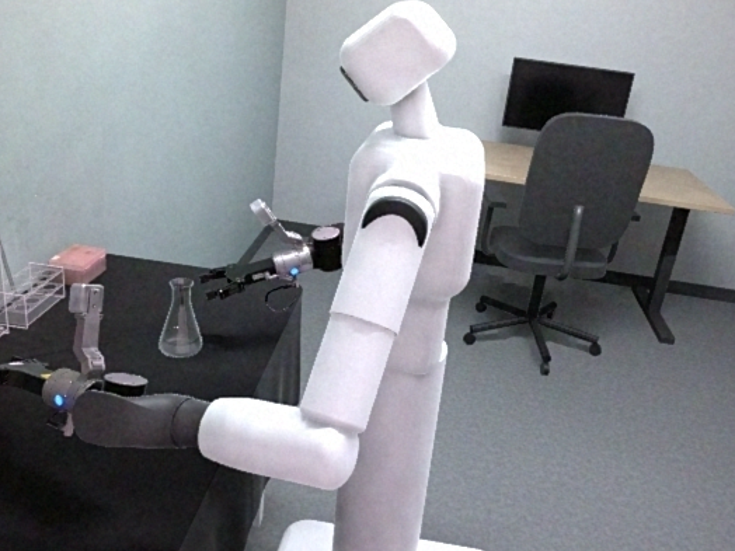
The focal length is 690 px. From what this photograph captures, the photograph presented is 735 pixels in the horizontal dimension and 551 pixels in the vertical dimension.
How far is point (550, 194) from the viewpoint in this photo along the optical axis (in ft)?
8.845

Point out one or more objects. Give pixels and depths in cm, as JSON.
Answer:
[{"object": "low test tube rack", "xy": [41, 275], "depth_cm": 150.9}, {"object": "erlenmeyer flask", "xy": [180, 313], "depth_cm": 137.1}]

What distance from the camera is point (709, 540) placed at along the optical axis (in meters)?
2.147

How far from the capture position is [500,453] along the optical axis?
243.6cm

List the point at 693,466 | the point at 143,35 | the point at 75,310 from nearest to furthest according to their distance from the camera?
the point at 75,310, the point at 143,35, the point at 693,466

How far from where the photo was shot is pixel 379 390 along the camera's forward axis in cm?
116.2

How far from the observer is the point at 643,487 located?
235.0cm

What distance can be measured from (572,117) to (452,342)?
1150mm

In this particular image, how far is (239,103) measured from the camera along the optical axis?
3082 millimetres

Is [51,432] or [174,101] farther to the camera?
[174,101]

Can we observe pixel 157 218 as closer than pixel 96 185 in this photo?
No

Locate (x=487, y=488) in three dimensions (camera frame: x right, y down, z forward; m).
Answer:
(0.391, 0.692, 2.260)

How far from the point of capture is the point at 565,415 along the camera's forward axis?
269.9 cm

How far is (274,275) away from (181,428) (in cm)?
52.5

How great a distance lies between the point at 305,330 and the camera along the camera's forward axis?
10.184 feet

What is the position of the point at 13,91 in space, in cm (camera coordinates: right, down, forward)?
(-72.6, -37.7, 141.9)

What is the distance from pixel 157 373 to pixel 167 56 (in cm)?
124.9

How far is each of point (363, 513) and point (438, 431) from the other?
128.6cm
